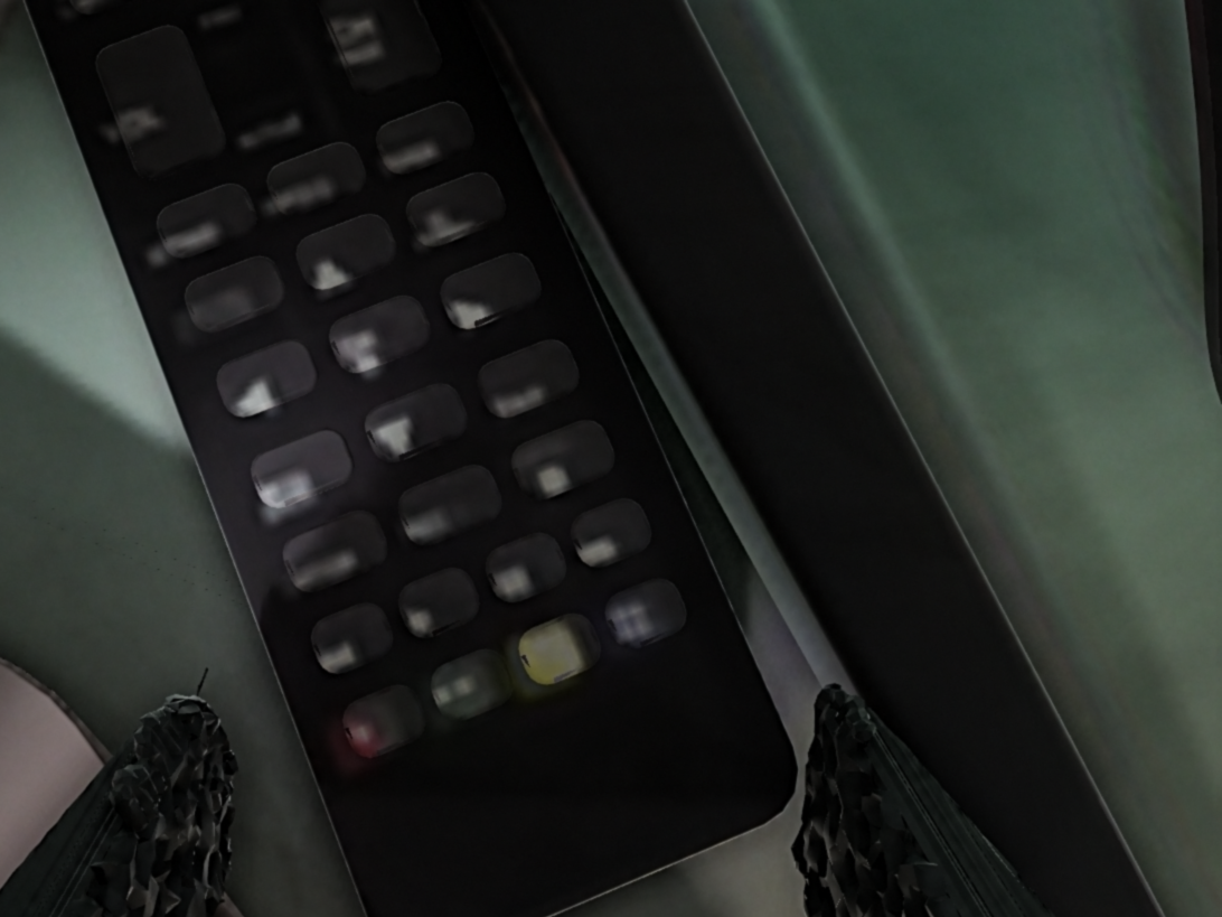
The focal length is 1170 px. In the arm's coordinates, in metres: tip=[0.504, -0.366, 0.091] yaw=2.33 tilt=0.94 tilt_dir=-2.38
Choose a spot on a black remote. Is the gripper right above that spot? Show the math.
Black remote: pixel (571, 662)
Spot straight below the gripper: (511, 736)
Gap right in the picture ≈ 0.006 m
Gap up in the picture ≈ 0.007 m
Picture right, in the arm's axes = (cos(yaw), sin(yaw)) = (cos(2.33), sin(2.33)) = (-0.688, 0.725)
Picture up, in the arm's axes = (-sin(yaw), cos(yaw)) = (-0.725, -0.688)
Move = gap right * picture right + gap up * picture up = 0.006 * (-0.688, 0.725) + 0.007 * (-0.725, -0.688) = (-0.009, 0.000) m
Target = tip + move = (0.504, -0.366) + (-0.009, 0.000) = (0.495, -0.366) m
Length of the move = sqrt((-0.009)^2 + 0.000^2) = 0.009 m
Lined up (within 0.02 m)? 0.009 < 0.02, so yes
